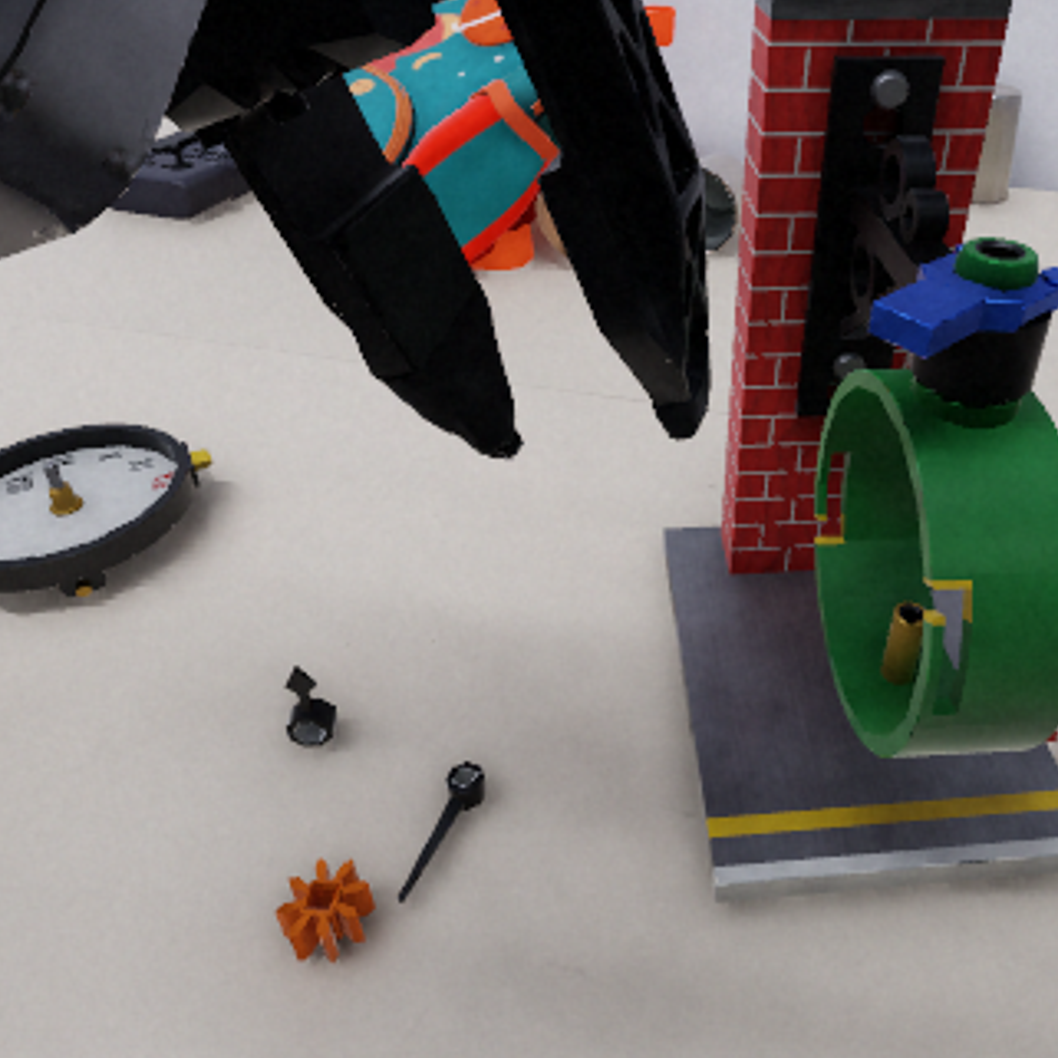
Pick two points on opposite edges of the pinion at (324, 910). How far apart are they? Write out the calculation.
Real span ≈ 2.6 cm
Opposite edges: (284, 935), (369, 884)
Span in pixels = √((369 - 284)² + (935 - 884)²) = 99 px
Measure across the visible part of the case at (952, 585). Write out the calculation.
Real span ≈ 8.0 cm
Opposite edges: (952, 398), (952, 753)
Span in pixels = 753 - 398 = 355 px
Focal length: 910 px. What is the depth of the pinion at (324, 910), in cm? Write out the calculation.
Distance from the camera = focal length × real span / span in pixels = 910 × 2.6 / 99 = 23.9 cm
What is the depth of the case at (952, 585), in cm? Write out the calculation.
Distance from the camera = focal length × real span / span in pixels = 910 × 8.0 / 355 = 20.5 cm
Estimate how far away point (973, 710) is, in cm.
19.5
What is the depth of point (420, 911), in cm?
25.5
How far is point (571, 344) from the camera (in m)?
0.529
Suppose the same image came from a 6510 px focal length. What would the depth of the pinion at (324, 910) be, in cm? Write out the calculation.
Distance from the camera = focal length × real span / span in pixels = 6510 × 2.6 / 99 = 171.0 cm
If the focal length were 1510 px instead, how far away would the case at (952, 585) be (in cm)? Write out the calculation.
Distance from the camera = focal length × real span / span in pixels = 1510 × 8.0 / 355 = 34.0 cm
